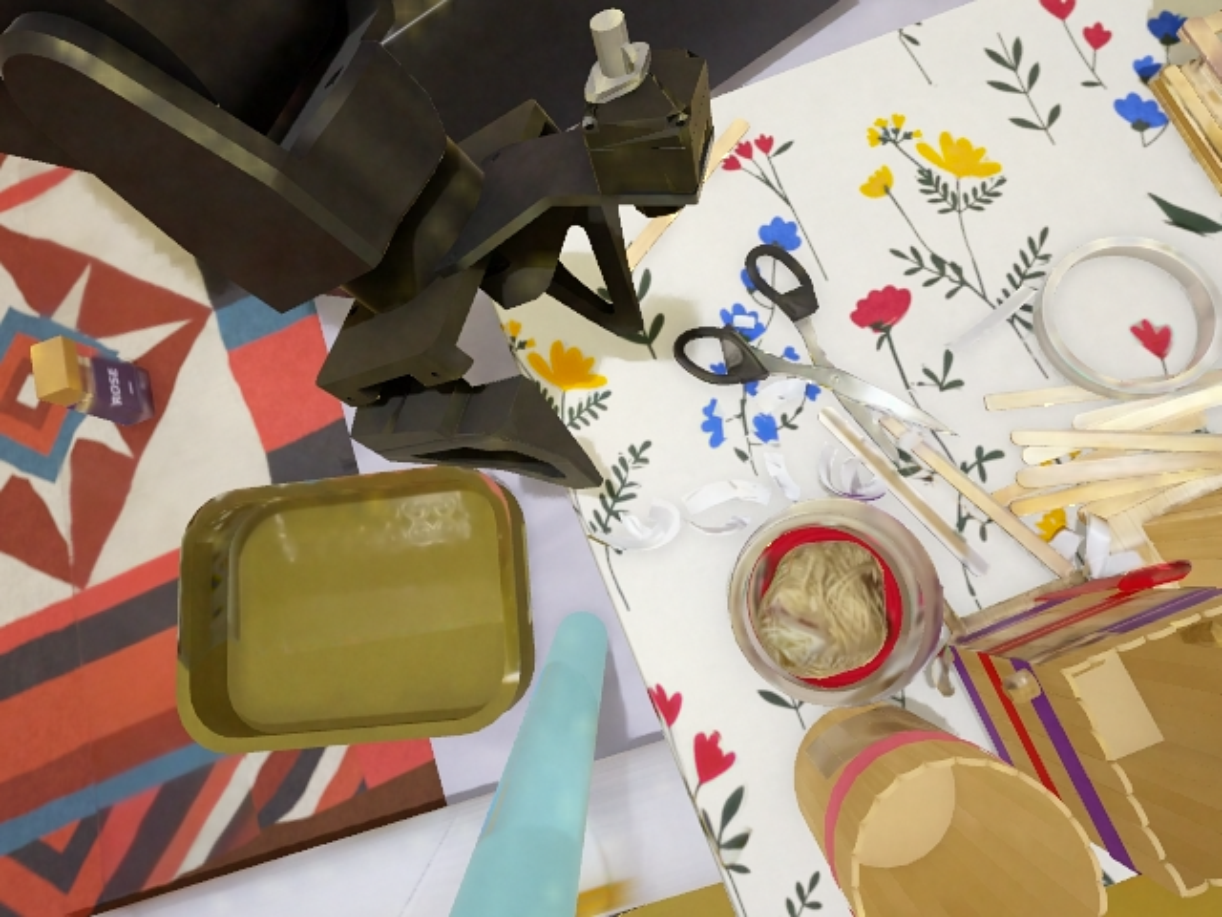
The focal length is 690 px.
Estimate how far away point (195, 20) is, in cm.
14.7
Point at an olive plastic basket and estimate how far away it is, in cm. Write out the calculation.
Location: (426, 631)
Edges: (177, 623), (530, 594)
Size in the image = sqrt((530 - 177)^2 + (623 - 594)^2) = 354 px
True size ≈ 25.3 cm
Depth = focal length * true size / size in the image = 690 * 25.3 / 354 = 49.3 cm
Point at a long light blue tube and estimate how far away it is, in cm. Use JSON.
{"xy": [512, 866], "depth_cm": 21.5}
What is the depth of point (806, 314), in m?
0.35
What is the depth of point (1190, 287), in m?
0.34
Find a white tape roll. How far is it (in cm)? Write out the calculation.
Location: (1209, 327)
Edges: (1072, 382), (1115, 237)
Size in the image = sqrt((1115 - 1072)^2 + (382 - 237)^2) = 151 px
True size ≈ 7.6 cm
Depth = focal length * true size / size in the image = 690 * 7.6 / 151 = 34.7 cm
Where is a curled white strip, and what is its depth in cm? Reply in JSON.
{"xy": [667, 522], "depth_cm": 33.9}
